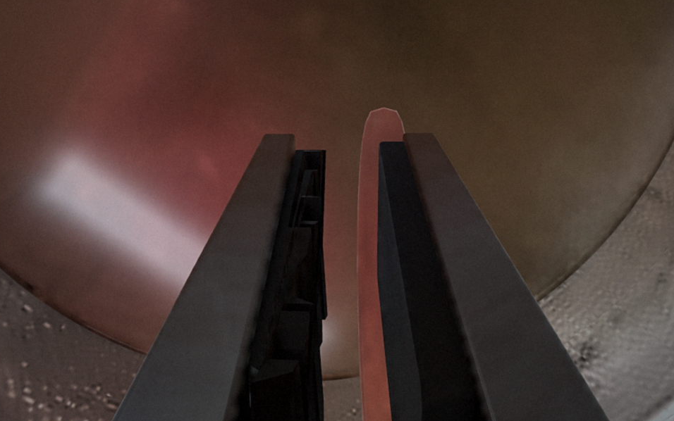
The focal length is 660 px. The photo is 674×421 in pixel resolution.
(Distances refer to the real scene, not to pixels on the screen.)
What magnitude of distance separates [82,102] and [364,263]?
165 mm

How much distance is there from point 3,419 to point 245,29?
0.471 feet

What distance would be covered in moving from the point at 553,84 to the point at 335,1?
0.08 metres

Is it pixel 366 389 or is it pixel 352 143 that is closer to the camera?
pixel 366 389

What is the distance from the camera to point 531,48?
227mm

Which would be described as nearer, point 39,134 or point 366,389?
point 366,389

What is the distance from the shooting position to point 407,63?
0.23 m

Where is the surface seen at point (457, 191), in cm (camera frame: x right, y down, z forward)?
(1.2, -0.2, 6.3)

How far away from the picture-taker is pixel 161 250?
23.4cm

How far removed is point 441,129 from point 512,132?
2.6 centimetres

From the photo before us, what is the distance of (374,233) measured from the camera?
87mm

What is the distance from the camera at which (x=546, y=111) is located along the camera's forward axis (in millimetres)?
233

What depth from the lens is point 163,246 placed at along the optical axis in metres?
0.23

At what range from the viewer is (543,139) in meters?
0.23

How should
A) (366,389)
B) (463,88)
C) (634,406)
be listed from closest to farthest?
(366,389)
(634,406)
(463,88)

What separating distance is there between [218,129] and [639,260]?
0.15m

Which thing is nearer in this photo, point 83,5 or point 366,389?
point 366,389

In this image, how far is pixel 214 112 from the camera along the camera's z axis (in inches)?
8.81

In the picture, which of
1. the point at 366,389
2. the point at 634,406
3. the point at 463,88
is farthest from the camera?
the point at 463,88

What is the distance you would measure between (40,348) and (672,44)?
9.56 inches

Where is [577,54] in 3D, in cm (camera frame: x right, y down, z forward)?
(8.4, -5.5, 22.9)

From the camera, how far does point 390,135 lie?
3.47 inches

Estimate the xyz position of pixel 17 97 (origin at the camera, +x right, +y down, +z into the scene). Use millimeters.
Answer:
(-106, -37, 217)
